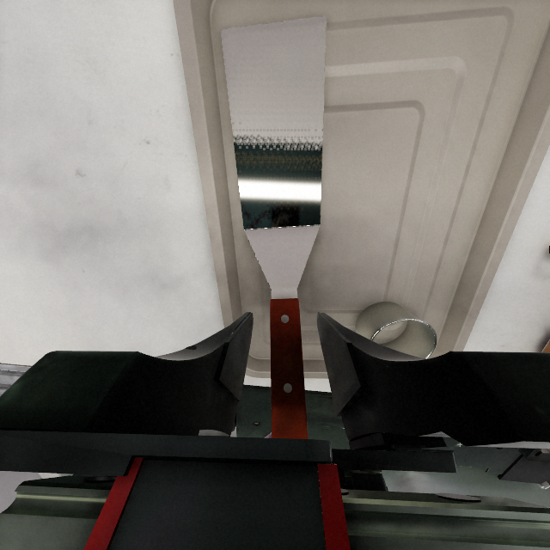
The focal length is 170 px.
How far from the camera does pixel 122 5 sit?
0.12 m

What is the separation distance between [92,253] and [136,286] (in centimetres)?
5.2

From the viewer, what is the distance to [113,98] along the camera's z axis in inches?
5.19

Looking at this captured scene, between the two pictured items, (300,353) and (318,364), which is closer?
(300,353)

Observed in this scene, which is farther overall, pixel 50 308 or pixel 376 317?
pixel 50 308

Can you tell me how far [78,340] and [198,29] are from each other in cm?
33.4

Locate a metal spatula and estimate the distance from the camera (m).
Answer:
(281, 192), 0.146 m

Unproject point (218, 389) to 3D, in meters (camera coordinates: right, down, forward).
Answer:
(-0.027, 0.055, 0.080)

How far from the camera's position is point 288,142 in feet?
0.44

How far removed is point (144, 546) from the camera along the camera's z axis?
0.02 meters

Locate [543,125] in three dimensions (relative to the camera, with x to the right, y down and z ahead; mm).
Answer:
(188, -104, 117)

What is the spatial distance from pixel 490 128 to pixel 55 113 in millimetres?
343

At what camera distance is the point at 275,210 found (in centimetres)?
15.1

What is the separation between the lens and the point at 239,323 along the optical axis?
0.11 meters

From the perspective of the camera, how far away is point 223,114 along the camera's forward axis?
0.13m

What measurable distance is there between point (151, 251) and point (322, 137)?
18.8cm

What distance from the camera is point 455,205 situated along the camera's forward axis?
14.5 centimetres
